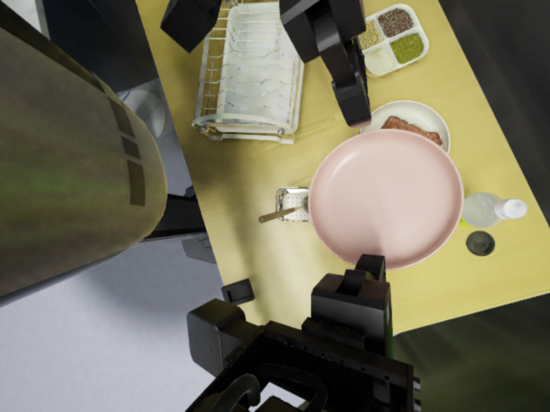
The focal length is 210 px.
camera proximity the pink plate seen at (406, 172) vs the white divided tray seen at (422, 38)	The pink plate.
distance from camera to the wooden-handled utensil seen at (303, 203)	52.7cm.
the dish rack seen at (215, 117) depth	47.6cm.
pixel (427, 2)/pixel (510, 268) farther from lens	Pixel (427, 2).
